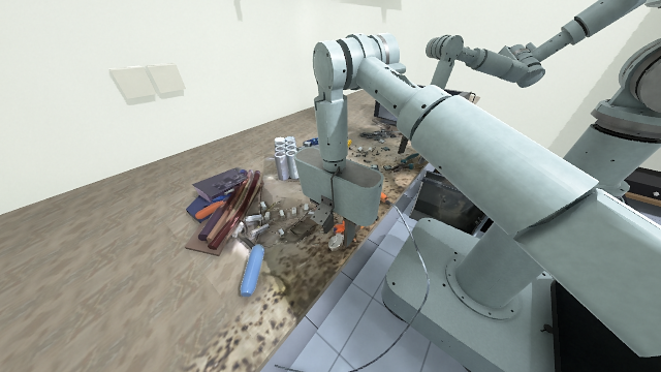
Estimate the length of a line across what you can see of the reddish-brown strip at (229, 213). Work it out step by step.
Physical span ≈ 7.1 cm
Opposite edges: (218, 206), (240, 221)
Apparent span = √((240 - 218)² + (221 - 206)²) = 27 px
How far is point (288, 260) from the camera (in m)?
0.422
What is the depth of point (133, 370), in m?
0.287
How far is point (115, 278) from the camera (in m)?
0.394
